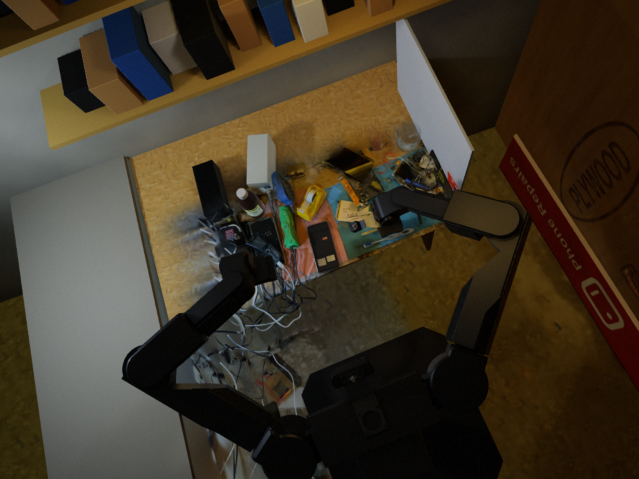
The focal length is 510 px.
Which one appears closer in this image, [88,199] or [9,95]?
[9,95]

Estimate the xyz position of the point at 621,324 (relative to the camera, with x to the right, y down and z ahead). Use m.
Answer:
(1.136, 0.318, 1.923)

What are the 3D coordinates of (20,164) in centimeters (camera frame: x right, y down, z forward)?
(-92.4, -23.0, 157.9)

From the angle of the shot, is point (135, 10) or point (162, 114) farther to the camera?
point (162, 114)

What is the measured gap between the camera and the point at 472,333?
1.10 m

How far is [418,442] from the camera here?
116.1 centimetres

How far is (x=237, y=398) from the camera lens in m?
1.12

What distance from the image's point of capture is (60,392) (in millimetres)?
1528

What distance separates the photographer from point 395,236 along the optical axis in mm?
1506

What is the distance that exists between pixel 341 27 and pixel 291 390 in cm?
155.4

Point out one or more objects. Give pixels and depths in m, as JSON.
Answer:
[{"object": "red sign", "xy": [534, 185], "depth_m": 2.100}, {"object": "clear glass cup", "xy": [406, 131], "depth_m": 1.525}, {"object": "yellow tape dispenser", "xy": [312, 197], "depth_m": 1.532}, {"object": "white rectangular box", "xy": [266, 153], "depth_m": 1.539}]

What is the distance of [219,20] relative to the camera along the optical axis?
1247 millimetres

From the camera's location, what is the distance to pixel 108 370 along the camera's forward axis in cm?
152.2

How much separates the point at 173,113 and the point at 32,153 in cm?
44.1

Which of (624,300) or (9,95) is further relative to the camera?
(624,300)

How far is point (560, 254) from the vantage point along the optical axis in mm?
2166

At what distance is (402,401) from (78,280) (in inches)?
43.15

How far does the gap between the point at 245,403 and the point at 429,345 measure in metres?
1.04
